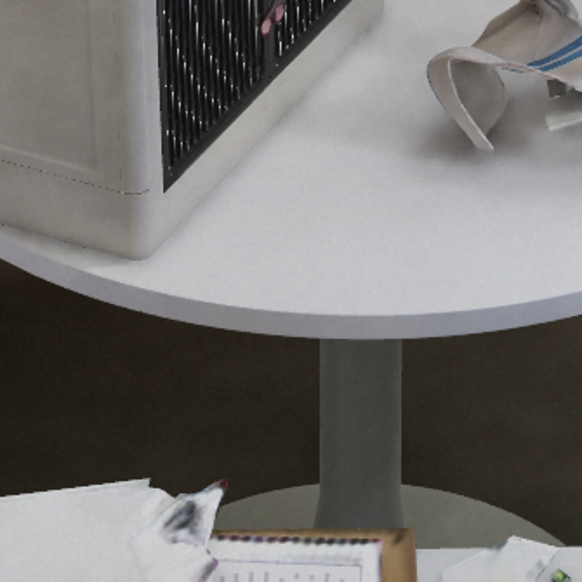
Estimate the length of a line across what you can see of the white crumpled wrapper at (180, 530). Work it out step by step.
Real size ≈ 5.4 cm
Edges: (135, 530), (211, 530)
Apparent size = 211 − 135 = 76 px
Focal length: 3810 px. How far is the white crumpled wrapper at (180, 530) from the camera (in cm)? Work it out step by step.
Depth = focal length × real size ÷ apparent size = 3810 × 5.4 ÷ 76 = 270.7 cm
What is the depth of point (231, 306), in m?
3.094
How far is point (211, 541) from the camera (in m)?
2.706
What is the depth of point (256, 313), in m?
3.092
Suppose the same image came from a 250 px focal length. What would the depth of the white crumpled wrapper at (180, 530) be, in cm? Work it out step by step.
Depth = focal length × real size ÷ apparent size = 250 × 5.4 ÷ 76 = 17.8 cm
